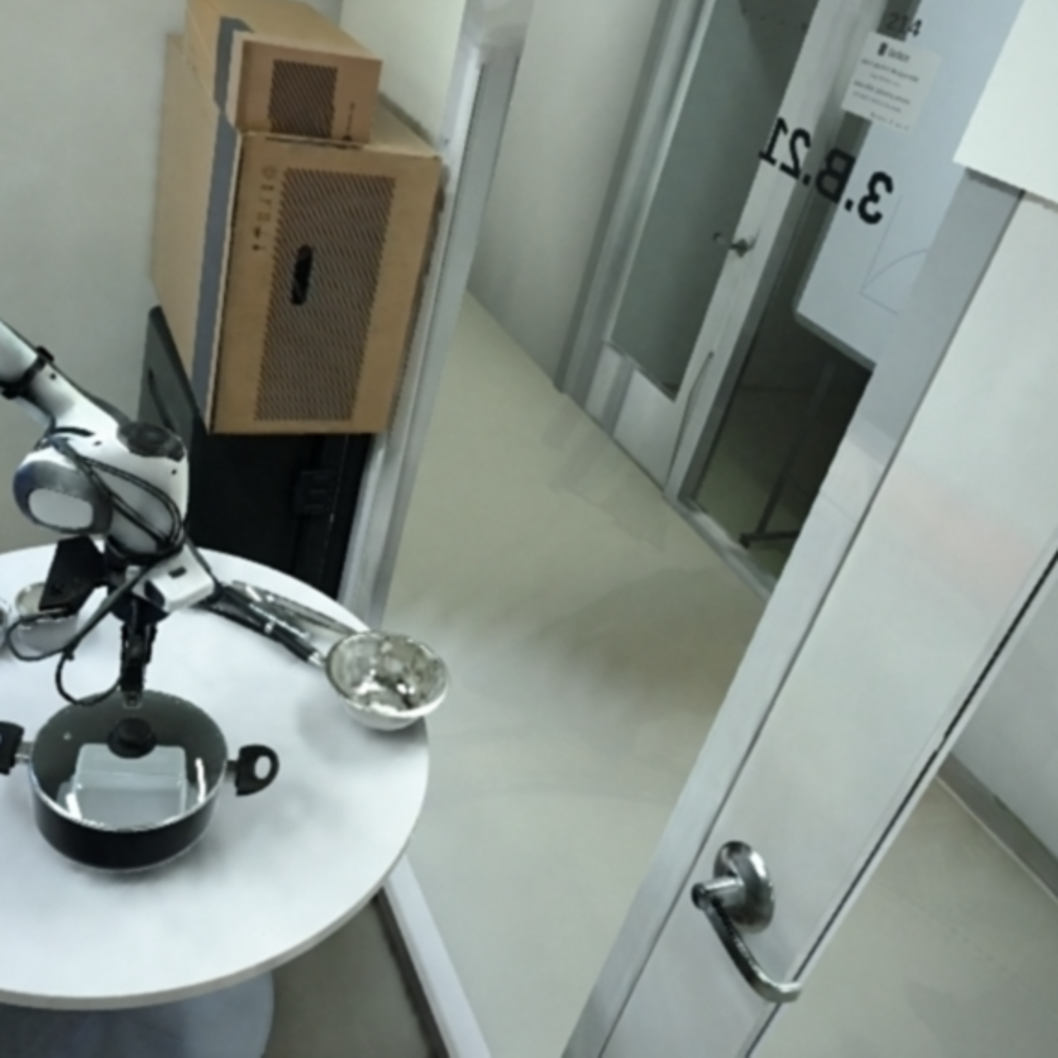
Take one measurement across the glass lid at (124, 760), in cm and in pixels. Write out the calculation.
Actual size ≈ 24.3 cm
Edge pixels: (30, 760), (227, 760)
Size in pixels = 227 − 30 = 197 px
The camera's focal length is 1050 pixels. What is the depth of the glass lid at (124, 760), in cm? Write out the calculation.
Depth = focal length × actual size / size in pixels = 1050 × 24.3 / 197 = 129.5 cm
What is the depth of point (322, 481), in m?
2.14
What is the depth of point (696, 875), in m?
1.24
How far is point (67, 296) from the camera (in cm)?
243.7
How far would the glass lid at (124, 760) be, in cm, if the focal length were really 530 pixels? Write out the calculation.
Depth = focal length × actual size / size in pixels = 530 × 24.3 / 197 = 65.4 cm
